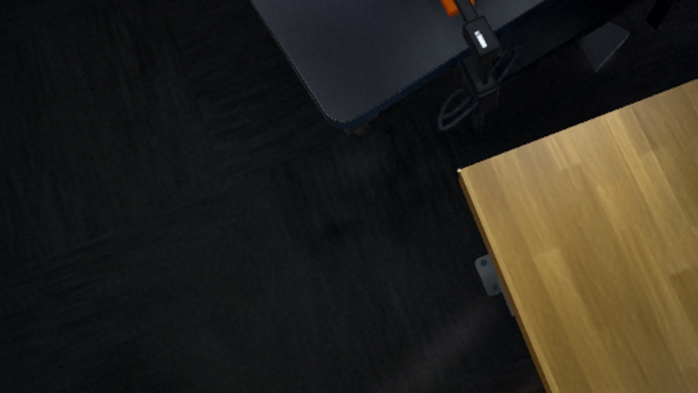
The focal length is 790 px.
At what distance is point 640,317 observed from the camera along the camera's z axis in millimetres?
725

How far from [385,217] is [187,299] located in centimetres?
41.5

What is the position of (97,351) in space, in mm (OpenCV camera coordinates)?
(-487, 300, 1526)

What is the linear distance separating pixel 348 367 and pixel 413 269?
0.720ft

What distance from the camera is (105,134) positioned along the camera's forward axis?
5.349ft

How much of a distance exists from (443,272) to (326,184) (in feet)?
0.934

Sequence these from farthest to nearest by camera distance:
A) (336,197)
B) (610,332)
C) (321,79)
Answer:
(336,197), (321,79), (610,332)

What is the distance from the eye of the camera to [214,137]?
62.96 inches

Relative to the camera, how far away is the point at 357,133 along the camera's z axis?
1.521 m

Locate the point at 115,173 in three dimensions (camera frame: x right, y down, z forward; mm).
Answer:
(-477, -46, 1607)

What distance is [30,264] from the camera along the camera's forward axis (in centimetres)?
158.5

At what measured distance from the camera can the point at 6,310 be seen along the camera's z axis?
1568 millimetres

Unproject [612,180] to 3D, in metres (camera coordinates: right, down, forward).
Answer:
(0.253, -0.015, 0.756)

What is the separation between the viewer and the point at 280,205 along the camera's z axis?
60.98 inches

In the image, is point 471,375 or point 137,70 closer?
point 471,375

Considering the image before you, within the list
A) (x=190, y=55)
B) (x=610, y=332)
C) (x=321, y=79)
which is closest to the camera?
(x=610, y=332)

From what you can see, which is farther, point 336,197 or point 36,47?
point 36,47

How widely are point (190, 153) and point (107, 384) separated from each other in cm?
47.6

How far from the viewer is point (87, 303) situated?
1551 millimetres

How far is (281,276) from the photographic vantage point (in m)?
1.516

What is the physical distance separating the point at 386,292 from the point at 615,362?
30.92 inches

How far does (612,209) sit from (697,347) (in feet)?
0.473

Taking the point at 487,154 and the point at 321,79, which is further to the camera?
the point at 487,154
